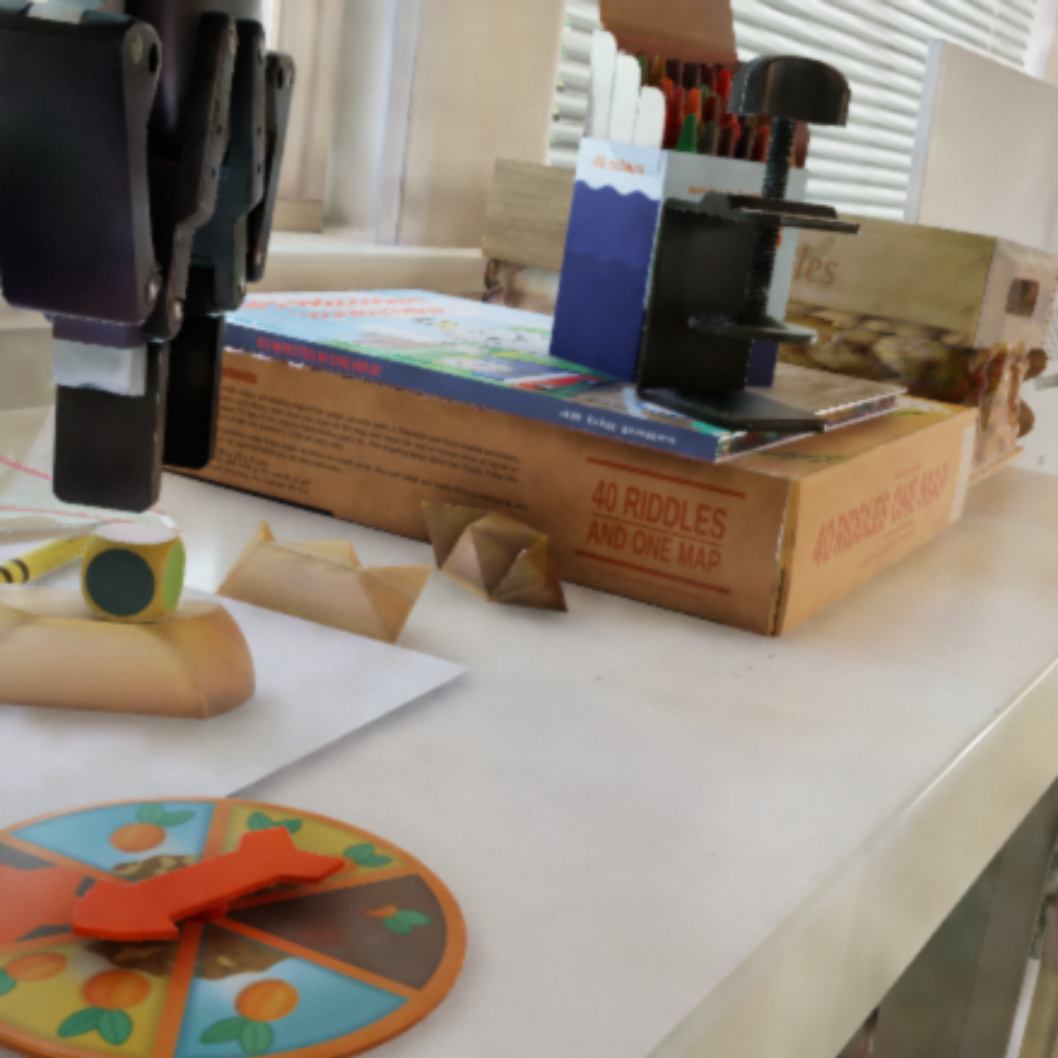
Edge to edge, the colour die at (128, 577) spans 2.4 cm.
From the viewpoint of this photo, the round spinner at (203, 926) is 27.9 cm away.
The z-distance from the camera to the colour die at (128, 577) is 36.0 cm.
